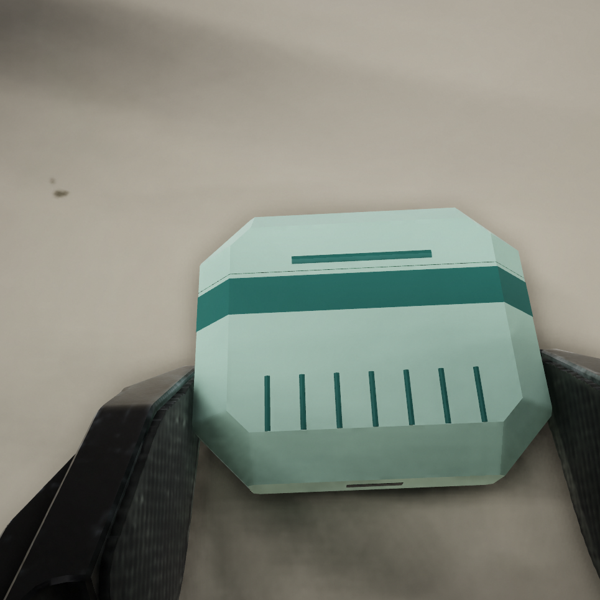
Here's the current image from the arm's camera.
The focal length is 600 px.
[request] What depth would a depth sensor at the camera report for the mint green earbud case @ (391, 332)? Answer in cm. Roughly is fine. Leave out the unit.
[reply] 9
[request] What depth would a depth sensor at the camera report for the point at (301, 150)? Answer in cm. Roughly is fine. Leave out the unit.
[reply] 14
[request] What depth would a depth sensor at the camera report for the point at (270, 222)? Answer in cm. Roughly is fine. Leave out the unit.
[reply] 10
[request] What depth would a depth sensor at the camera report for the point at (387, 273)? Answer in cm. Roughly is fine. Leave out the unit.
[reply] 9
